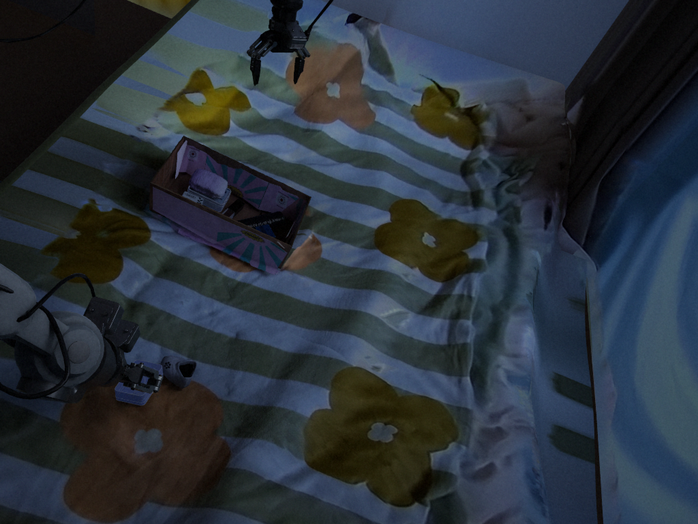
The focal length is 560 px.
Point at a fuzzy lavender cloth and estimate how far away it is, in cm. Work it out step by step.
Pixel: (198, 179)
Edge pixels: (191, 176), (225, 190)
Size in pixels = √((225 - 191)² + (190 - 176)²) = 37 px
True size ≈ 8.0 cm
Depth = focal length × true size / size in pixels = 560 × 8.0 / 37 = 121.1 cm
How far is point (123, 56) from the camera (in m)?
2.390
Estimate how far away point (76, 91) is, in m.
2.177
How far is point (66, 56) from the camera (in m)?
2.284
